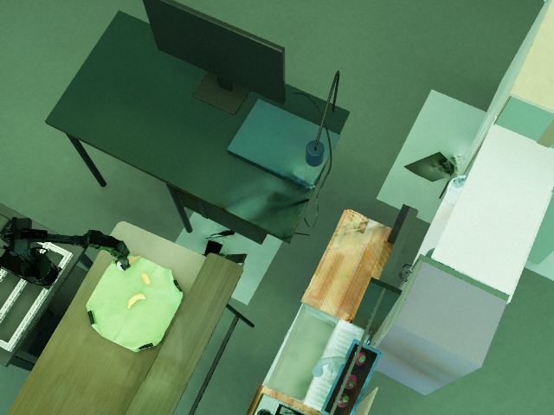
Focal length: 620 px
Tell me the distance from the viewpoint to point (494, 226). Around 2.05 m
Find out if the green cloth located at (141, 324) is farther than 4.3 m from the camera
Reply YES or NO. NO
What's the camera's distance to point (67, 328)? Around 2.08 m
